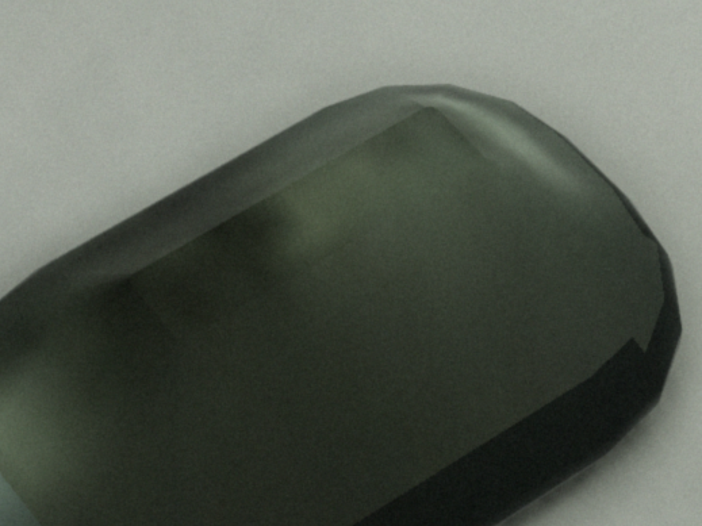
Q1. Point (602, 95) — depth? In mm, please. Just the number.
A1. 438

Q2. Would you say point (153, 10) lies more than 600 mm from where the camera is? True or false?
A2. false

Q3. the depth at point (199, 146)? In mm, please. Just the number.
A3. 432

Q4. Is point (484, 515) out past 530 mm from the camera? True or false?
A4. false

